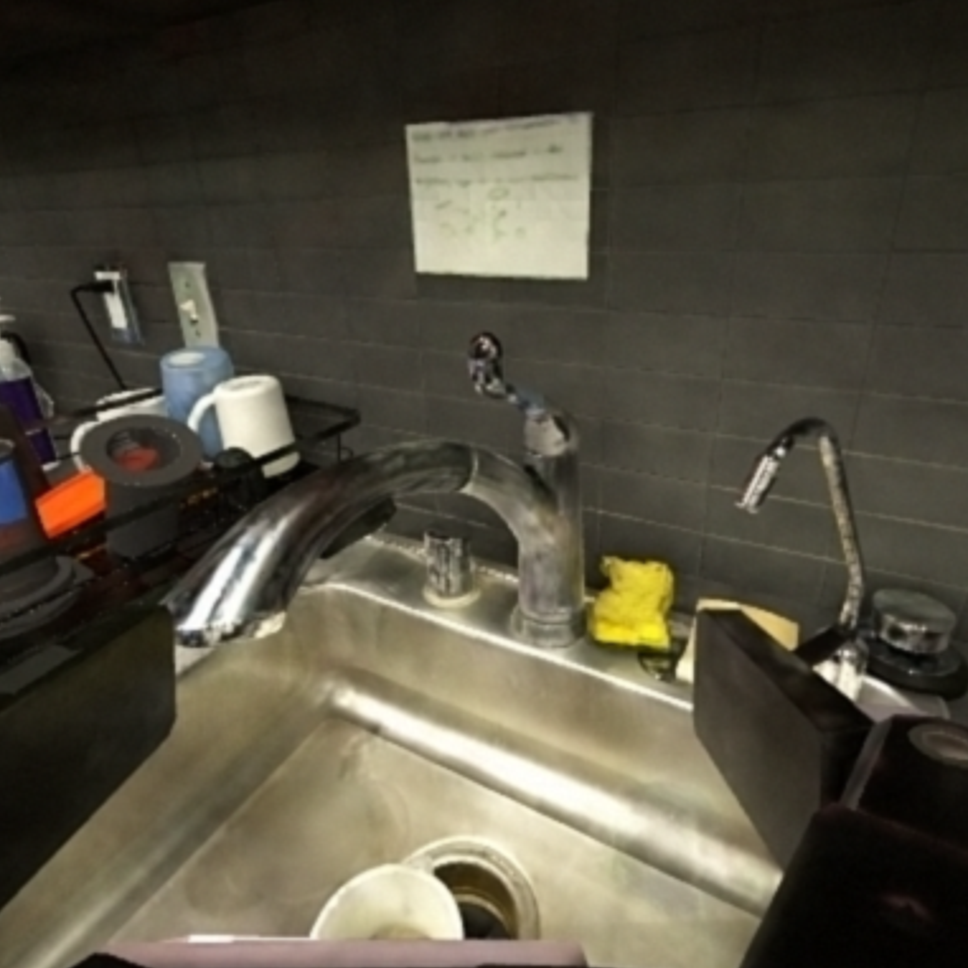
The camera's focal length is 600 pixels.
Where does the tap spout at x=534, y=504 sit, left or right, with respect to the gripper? Right.
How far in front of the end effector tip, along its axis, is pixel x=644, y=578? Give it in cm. Approx. 39.9 cm.
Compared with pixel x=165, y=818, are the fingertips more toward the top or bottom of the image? Top.
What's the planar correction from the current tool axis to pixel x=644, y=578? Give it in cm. 14.2 cm to the right, 11.6 cm down.
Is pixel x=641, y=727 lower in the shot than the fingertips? Yes.
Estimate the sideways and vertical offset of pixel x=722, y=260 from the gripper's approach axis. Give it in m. 0.185 m to the right, 0.143 m up.
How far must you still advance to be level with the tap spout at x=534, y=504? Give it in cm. Approx. 30.8 cm.
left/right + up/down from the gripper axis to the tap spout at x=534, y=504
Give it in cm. 4.0 cm to the right, 3.4 cm down.
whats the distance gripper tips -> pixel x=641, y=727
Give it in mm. Approx. 395 mm.
